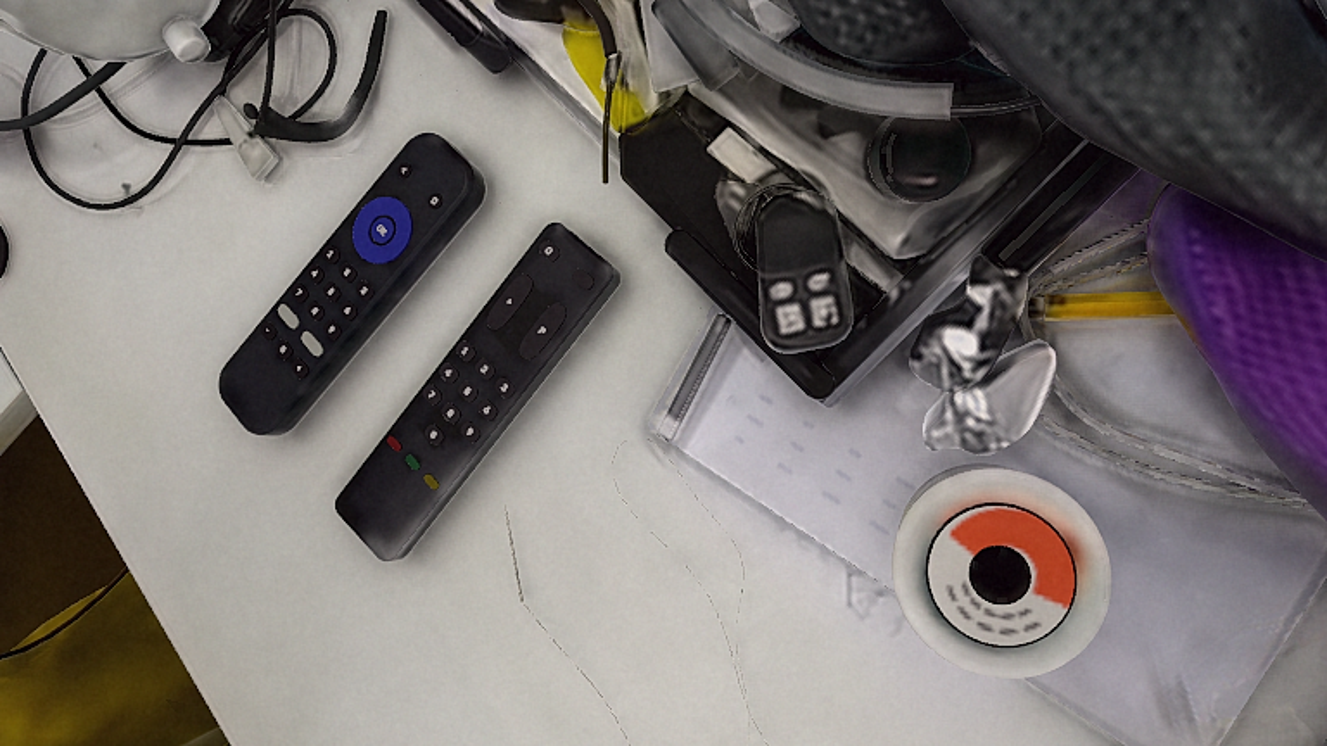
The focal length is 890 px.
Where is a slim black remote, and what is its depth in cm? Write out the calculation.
Pixel: (455, 415)
Edge pixels: (361, 540), (590, 245)
Apparent span = sqrt((590 - 361)^2 + (540 - 245)^2) = 373 px
Real span: about 14.1 cm
Depth = focal length * real span / apparent span = 890 * 14.1 / 373 = 33.6 cm
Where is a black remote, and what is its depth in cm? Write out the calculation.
Pixel: (432, 194)
Edge pixels: (238, 419), (461, 153)
Apparent span = sqrt((461 - 238)^2 + (419 - 153)^2) = 347 px
Real span: about 14.0 cm
Depth = focal length * real span / apparent span = 890 * 14.0 / 347 = 35.9 cm
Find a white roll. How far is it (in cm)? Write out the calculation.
Pixel: (1032, 620)
Edge pixels: (973, 673), (1029, 475)
Apparent span = sqrt((1029 - 973)^2 + (673 - 475)^2) = 206 px
Real span: about 4.2 cm
Depth = focal length * real span / apparent span = 890 * 4.2 / 206 = 18.1 cm
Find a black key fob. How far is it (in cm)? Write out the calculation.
Pixel: (816, 304)
Edge pixels: (751, 271), (841, 240)
Apparent span = sqrt((841 - 751)^2 + (271 - 240)^2) = 95 px
Real span: about 2.9 cm
Depth = focal length * real span / apparent span = 890 * 2.9 / 95 = 27.2 cm
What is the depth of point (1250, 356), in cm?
21.6
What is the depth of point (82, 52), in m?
0.35
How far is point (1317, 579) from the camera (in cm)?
25.6
